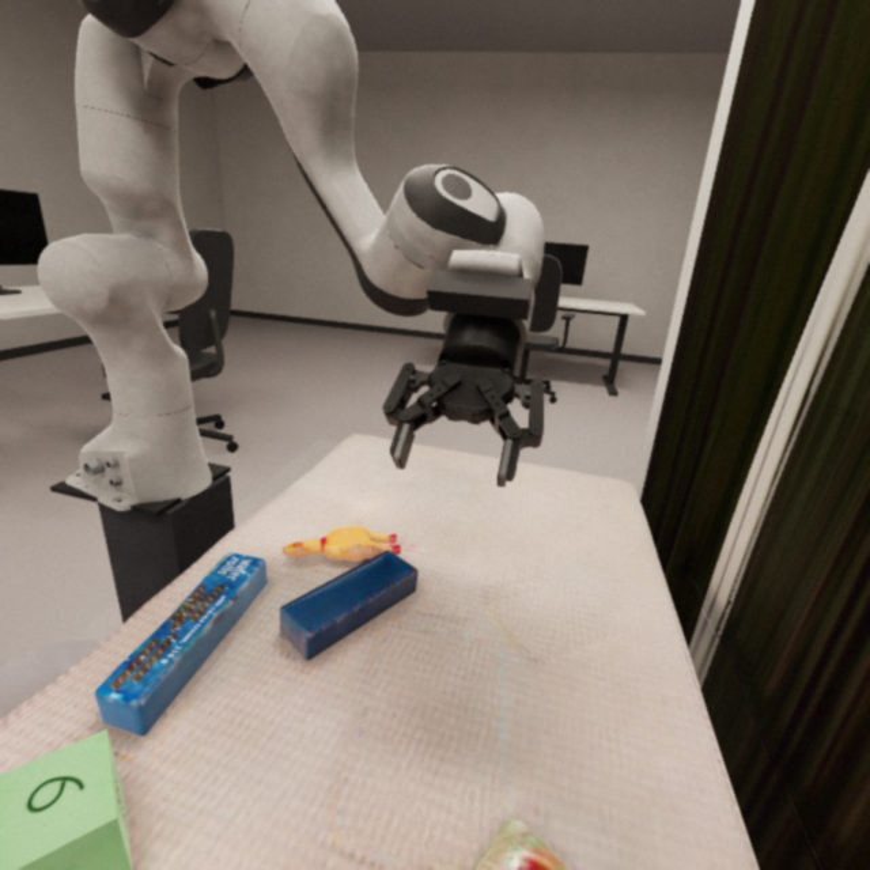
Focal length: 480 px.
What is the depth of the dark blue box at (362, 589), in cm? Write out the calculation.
Physical span ~ 16.1 cm
Endpoints: (287, 639), (406, 561)
Apparent span = sqrt((406 - 287)**2 + (639 - 561)**2) = 142 px
Depth = focal length * physical span / apparent span = 480 * 16.1 / 142 = 54.4 cm
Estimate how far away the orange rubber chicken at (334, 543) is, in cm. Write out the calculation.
Physical span ~ 13.5 cm
Endpoints: (288, 543), (391, 543)
Apparent span = 391 - 288 = 103 px
Depth = focal length * physical span / apparent span = 480 * 13.5 / 103 = 62.9 cm
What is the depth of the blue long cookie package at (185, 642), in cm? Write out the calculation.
Physical span ~ 5.5 cm
Endpoints: (162, 623), (206, 659)
Apparent span = sqrt((206 - 162)**2 + (659 - 623)**2) = 57 px
Depth = focal length * physical span / apparent span = 480 * 5.5 / 57 = 46.3 cm
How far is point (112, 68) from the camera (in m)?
0.55
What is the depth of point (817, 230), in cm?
90.0
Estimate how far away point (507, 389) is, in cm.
44.5
